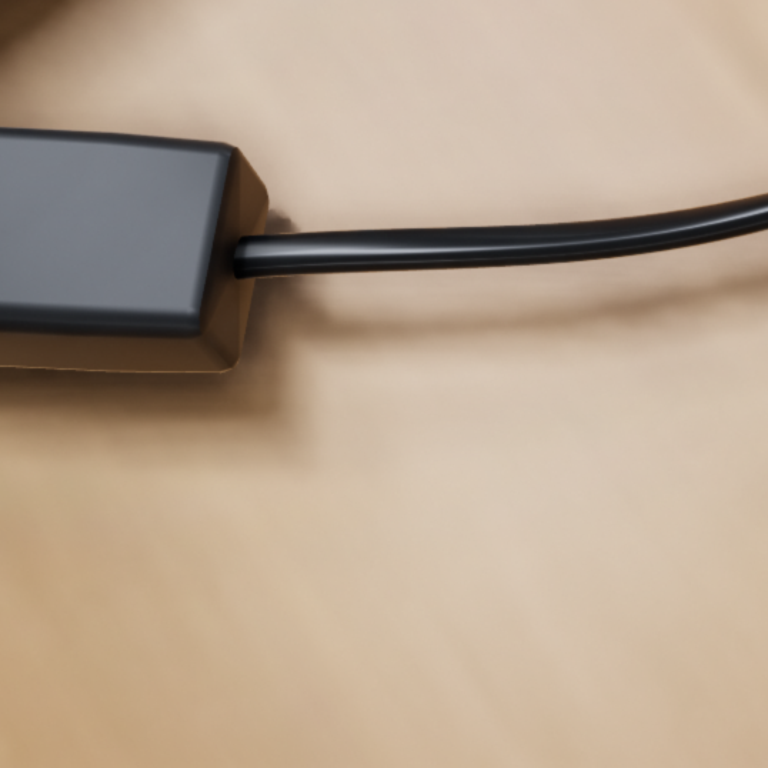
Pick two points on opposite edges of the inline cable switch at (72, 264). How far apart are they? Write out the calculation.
True size ≈ 2.8 cm
Opposite edges: (67, 369), (79, 129)
Size in pixels = √((79 − 67)² + (369 − 129)²) = 240 px
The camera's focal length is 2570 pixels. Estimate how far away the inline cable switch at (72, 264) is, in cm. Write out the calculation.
Distance from the camera = focal length × true size / size in pixels = 2570 × 2.8 / 240 = 30.0 cm
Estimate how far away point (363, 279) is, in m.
0.31
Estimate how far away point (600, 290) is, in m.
0.31
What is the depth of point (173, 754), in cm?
29.8
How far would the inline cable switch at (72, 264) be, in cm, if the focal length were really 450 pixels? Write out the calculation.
Distance from the camera = focal length × true size / size in pixels = 450 × 2.8 / 240 = 5.2 cm
